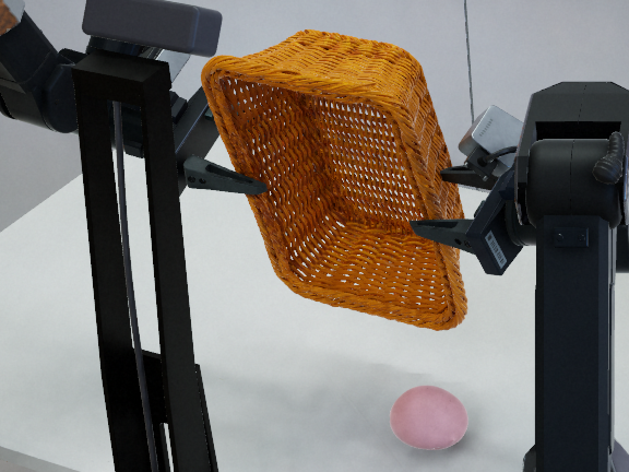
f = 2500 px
Operator: The orange-brown wicker basket seen at <406, 96> or the spot at pixel <487, 83>, which one's closer? Tell me briefly.
Robot: The orange-brown wicker basket seen at <406, 96>.
Operator: Do you think the spot at pixel <546, 266> or the pink peach seen at <415, 425> is closer to the camera? Tell me briefly.
Robot: The spot at pixel <546, 266> is closer to the camera.
Operator: is the camera less than 3.1 m away from the spot at pixel <329, 374>
Robot: Yes.
Operator: Judging from the image, how far is the orange-brown wicker basket seen at <406, 96> from the pink peach seen at <415, 425>? Roughly is fine. Tell me briefly.
Robot: It's about 0.3 m.
Operator: From the camera, how far is the spot at pixel <85, 81>? Roughly is fine. Tell me briefly.
Robot: It's about 1.8 m away.
Operator: Say the depth of the spot at pixel <538, 320>. Roughly is fine. Tell me briefly.
Robot: Roughly 1.7 m from the viewpoint.
